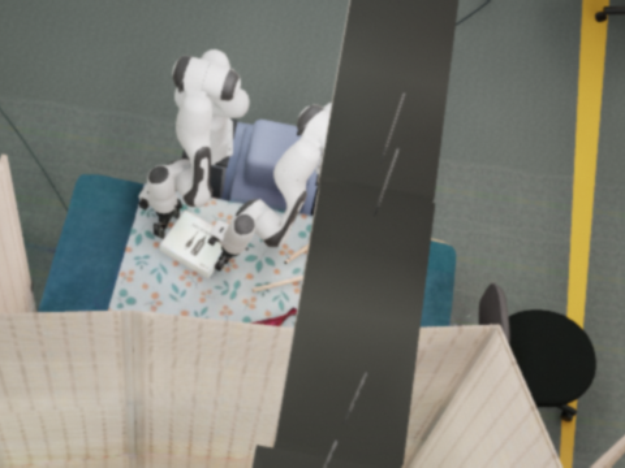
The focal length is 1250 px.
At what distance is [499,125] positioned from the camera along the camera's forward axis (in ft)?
18.87

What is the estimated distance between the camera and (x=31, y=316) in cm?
322.3

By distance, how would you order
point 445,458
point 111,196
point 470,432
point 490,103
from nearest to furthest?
point 470,432 → point 445,458 → point 111,196 → point 490,103

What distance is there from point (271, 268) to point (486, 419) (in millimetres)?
1122

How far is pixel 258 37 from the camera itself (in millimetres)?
5813

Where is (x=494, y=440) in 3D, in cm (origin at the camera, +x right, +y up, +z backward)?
(52.5, -59.6, -361.7)

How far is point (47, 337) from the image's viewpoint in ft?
11.03

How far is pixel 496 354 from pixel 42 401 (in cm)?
138.3

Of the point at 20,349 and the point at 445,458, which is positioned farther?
the point at 445,458

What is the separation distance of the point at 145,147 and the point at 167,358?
210.3cm

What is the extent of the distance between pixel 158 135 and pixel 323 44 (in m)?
0.92

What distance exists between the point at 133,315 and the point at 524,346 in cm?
199.0

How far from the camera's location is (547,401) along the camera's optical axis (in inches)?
184.48

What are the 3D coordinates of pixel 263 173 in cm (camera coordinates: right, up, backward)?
(-18.2, 22.6, -468.9)

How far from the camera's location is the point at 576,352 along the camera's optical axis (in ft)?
15.71

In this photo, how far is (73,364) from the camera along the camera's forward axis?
11.652 ft

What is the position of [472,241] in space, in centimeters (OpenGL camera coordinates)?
(69.5, -3.1, -545.6)

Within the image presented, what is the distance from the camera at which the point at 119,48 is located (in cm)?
569.1

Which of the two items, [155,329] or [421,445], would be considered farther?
[421,445]

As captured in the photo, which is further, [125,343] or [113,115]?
[113,115]

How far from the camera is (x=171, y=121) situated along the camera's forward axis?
5549 mm

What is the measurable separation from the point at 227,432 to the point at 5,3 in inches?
103.21

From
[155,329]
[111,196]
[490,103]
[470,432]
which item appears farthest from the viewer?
[490,103]
